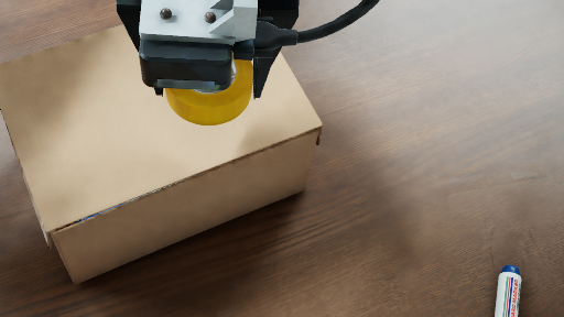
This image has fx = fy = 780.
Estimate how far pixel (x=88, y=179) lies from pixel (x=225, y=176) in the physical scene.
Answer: 9.1 cm.
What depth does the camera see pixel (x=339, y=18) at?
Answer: 36.5 cm.
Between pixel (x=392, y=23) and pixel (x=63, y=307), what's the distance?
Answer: 38.2 cm.
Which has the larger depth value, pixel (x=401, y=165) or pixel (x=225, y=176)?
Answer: Pixel (x=401, y=165).
